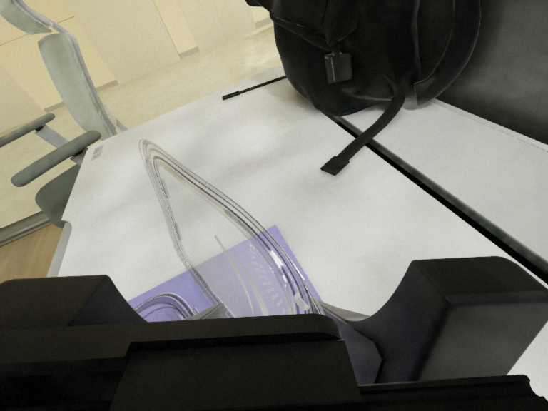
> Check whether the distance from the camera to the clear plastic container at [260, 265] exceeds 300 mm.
no
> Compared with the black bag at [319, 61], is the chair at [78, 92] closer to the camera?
no
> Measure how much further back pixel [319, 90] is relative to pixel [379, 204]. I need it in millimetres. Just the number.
176
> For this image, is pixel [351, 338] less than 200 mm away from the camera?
yes
